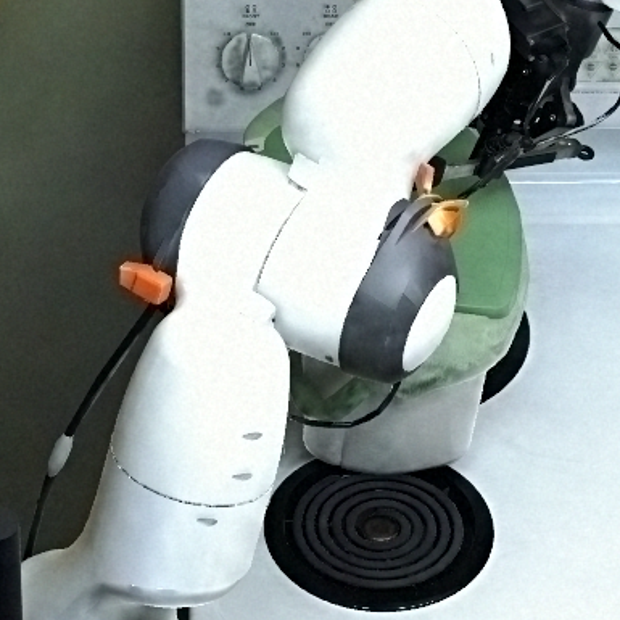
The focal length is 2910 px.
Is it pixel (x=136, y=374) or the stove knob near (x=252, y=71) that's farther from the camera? the stove knob near (x=252, y=71)
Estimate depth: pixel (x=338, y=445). about 8.0 feet
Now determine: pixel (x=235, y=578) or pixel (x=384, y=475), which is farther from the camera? pixel (x=384, y=475)
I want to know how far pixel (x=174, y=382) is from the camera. about 6.0 feet
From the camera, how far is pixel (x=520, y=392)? about 8.4 feet
